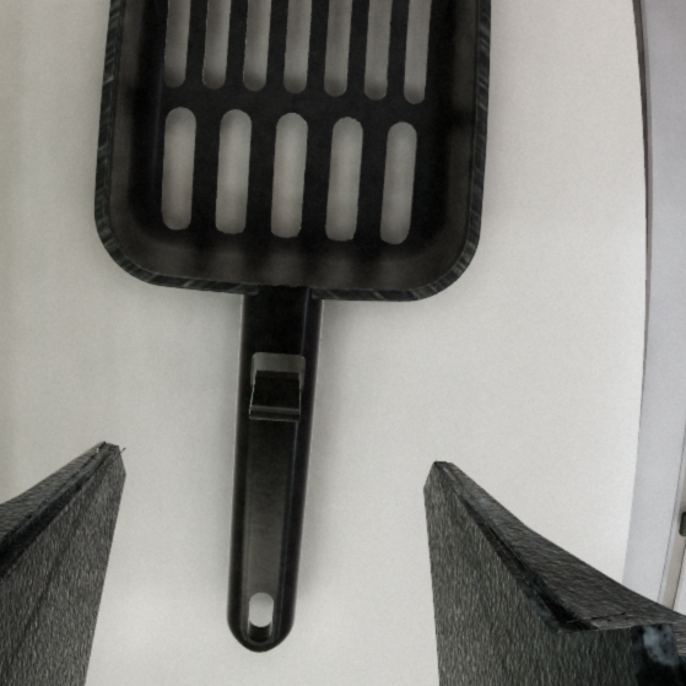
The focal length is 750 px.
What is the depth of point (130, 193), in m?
0.205
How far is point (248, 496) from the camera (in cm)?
20.6
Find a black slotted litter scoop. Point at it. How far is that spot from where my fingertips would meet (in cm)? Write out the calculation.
Where the fingertips would meet: pixel (277, 444), depth ≈ 14.3 cm
Black slotted litter scoop: pixel (139, 32), depth ≈ 19.1 cm
Forward = object depth − fingertip depth = 19.1 − 14.3 = 4.8 cm
Right of the fingertips ≈ -3.7 cm
Down from the fingertips ≈ -10.7 cm
Straight-line distance = √(forward² + right² + down²) = √(4.8² + (-3.7)² + (-10.7)²) = 12.3 cm
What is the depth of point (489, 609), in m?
0.102
